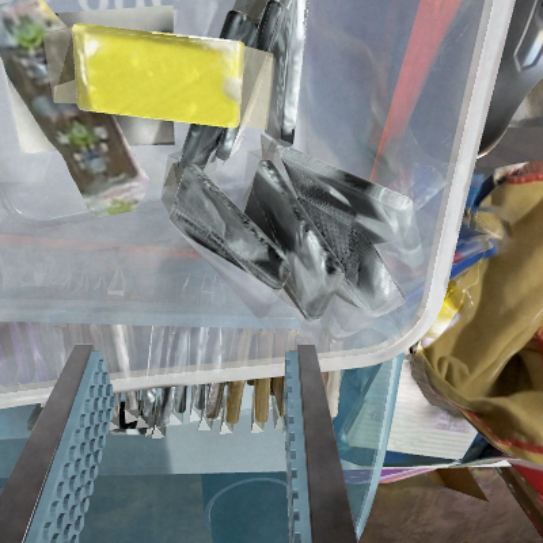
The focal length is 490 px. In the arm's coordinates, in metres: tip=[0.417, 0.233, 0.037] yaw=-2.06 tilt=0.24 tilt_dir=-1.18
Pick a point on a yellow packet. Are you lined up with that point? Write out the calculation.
Yellow packet: at (231, 69)
Going straight down, the gripper lands at: (187, 227)
Offset right in the image ≈ 0.022 m
Offset up in the image ≈ 0.067 m
Image right, in the arm's axes = (cos(yaw), sin(yaw)) = (cos(-2.06), sin(-2.06)) = (-0.470, -0.883)
Image up, in the arm's axes = (-sin(yaw), cos(yaw)) = (0.883, -0.470)
Move = offset right × image right + offset up × image up = 0.022 × (-0.470, -0.883) + 0.067 × (0.883, -0.470) = (0.049, -0.051) m
Target = tip + move = (0.417, 0.233) + (0.049, -0.051) = (0.466, 0.182) m
Distance to move = √(0.049² + (-0.051)²) = 0.071 m
Lined up (within 0.02 m)? 0.071 ≥ 0.02, so no
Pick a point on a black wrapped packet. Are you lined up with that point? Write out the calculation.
Black wrapped packet: at (315, 242)
Going straight down, the gripper lands at: (187, 227)
Offset right in the image ≈ 0.045 m
Offset up in the image ≈ 0.015 m (measured parallel to the ground, though from here the point appears below the landing spot)
Image right, in the arm's axes = (cos(yaw), sin(yaw)) = (cos(-2.06), sin(-2.06)) = (-0.470, -0.883)
Image up, in the arm's axes = (-sin(yaw), cos(yaw)) = (0.883, -0.470)
Move = offset right × image right + offset up × image up = 0.045 × (-0.470, -0.883) + 0.015 × (0.883, -0.470) = (-0.008, -0.047) m
Target = tip + move = (0.417, 0.233) + (-0.008, -0.047) = (0.409, 0.186) m
Distance to move = √((-0.008)² + (-0.047)²) = 0.048 m
Lined up (within 0.02 m)? 0.048 ≥ 0.02, so no
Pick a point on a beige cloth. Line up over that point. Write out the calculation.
Beige cloth: at (494, 315)
Going straight down, the gripper lands at: (187, 227)
Offset right in the image ≈ 0.196 m
Offset up in the image ≈ -0.092 m
Image right, in the arm's axes = (cos(yaw), sin(yaw)) = (cos(-2.06), sin(-2.06)) = (-0.470, -0.883)
Image up, in the arm's axes = (-sin(yaw), cos(yaw)) = (0.883, -0.470)
Move = offset right × image right + offset up × image up = 0.196 × (-0.470, -0.883) + (-0.092) × (0.883, -0.470) = (-0.173, -0.130) m
Target = tip + move = (0.417, 0.233) + (-0.173, -0.130) = (0.244, 0.103) m
Distance to move = √((-0.173)² + (-0.130)²) = 0.216 m
Already lined up (within 0.02 m)? 0.216 ≥ 0.02, so no
